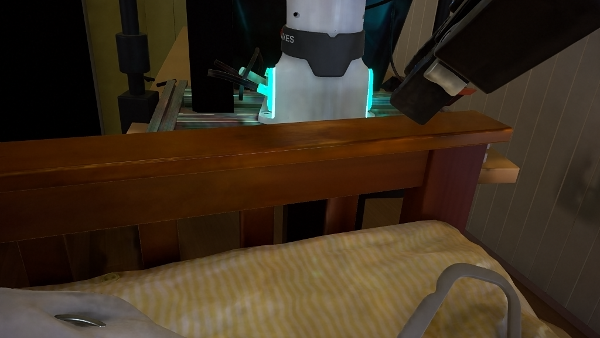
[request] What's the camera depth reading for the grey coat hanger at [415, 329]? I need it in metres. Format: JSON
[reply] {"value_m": 0.244}
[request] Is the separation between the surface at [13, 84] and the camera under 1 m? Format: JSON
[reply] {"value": false}
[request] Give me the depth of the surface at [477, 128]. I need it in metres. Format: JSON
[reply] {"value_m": 0.449}
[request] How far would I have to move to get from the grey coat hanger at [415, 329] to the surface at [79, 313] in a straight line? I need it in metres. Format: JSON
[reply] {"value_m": 0.172}
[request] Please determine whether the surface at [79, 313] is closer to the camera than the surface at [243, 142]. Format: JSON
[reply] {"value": true}
